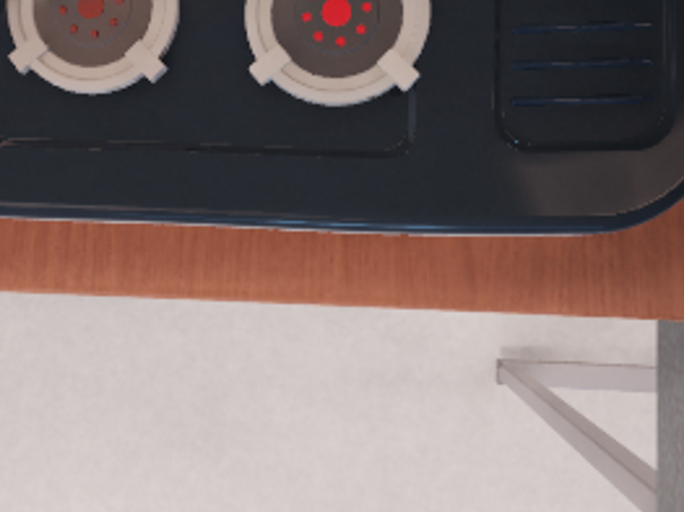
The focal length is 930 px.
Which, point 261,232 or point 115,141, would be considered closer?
point 115,141

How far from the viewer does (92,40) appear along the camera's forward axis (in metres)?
0.410

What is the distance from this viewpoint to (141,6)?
1.349 feet

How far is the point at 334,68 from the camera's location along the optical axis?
0.410 meters

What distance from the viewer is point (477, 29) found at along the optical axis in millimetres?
409

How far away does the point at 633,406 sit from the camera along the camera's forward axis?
1.172 m

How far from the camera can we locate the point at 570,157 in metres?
0.410

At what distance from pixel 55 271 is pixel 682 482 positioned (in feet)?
1.105

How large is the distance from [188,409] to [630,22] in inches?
34.71

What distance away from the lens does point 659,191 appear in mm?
409

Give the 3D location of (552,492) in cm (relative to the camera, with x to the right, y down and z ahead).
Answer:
(24.5, 27.7, 117.5)

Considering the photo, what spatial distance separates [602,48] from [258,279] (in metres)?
0.189

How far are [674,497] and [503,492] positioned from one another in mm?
669

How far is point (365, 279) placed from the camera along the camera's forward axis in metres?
0.456

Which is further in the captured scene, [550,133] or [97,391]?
[97,391]

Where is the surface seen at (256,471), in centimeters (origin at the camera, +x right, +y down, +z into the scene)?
(-10.9, 26.4, 117.9)
